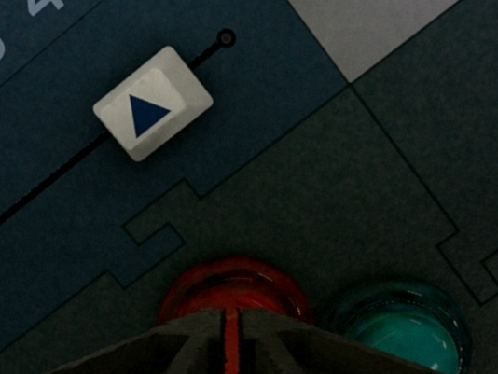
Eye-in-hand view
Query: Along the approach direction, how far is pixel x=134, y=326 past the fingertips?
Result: Roughly 0.9 inches ahead of the tips.
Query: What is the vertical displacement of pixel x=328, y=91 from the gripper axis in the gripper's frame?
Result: 1.7 inches up in the tool frame.
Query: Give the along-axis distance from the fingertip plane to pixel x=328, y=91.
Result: Pixel x=328, y=91: 0.9 inches.
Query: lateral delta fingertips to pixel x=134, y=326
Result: 0.8 inches to the left, roughly.
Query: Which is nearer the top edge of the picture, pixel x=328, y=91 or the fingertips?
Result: Pixel x=328, y=91 is closer to the top edge than the fingertips.
